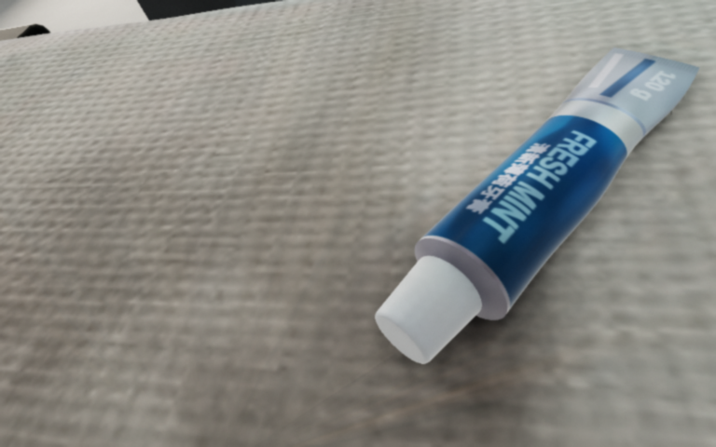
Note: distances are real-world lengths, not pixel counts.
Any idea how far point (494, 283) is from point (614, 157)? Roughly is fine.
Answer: 8 cm
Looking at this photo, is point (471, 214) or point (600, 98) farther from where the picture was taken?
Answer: I think point (600, 98).
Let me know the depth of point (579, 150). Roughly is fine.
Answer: Maybe 16 cm.
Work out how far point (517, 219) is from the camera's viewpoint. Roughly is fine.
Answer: Roughly 14 cm.
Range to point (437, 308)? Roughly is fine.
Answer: Approximately 14 cm.
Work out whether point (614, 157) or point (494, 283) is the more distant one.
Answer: Point (614, 157) lies farther out.
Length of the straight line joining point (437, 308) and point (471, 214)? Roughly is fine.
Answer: Approximately 3 cm.
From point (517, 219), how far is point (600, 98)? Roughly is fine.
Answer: About 8 cm apart.
